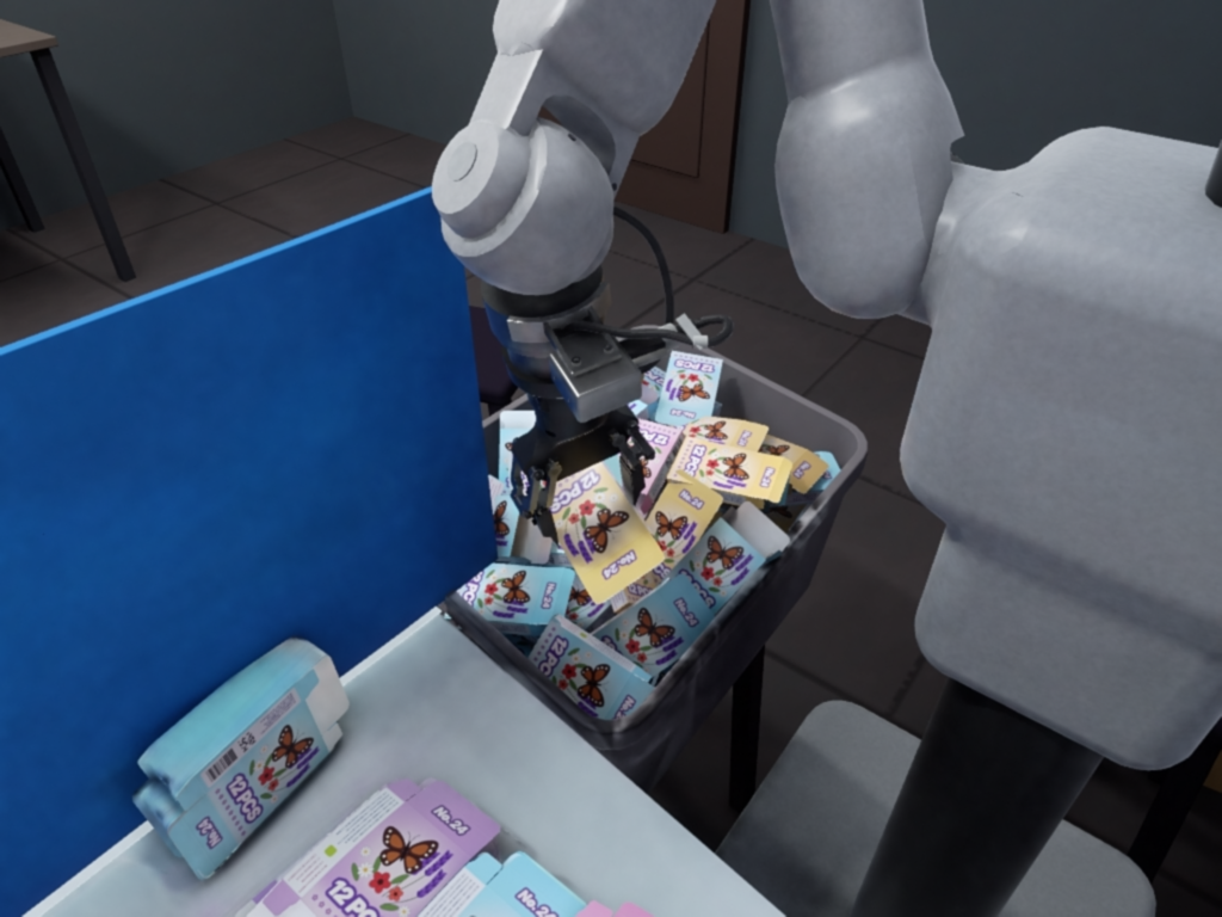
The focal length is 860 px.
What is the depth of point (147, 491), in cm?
52.8
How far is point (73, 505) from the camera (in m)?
0.496
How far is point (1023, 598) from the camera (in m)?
0.578
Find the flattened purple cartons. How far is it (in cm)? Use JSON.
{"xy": [413, 839], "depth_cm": 58.5}
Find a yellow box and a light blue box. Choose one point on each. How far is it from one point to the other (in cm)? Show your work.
Yellow box: pixel (745, 481), depth ~ 89.7 cm
Light blue box: pixel (214, 785), depth ~ 58.8 cm
Gap across the image ~ 45.6 cm
Depth gap = 89.7 - 58.8 = 30.9 cm
Distance = sqrt(gap across the image**2 + depth gap**2) = sqrt(45.6**2 + 30.9**2) = 55.1 cm
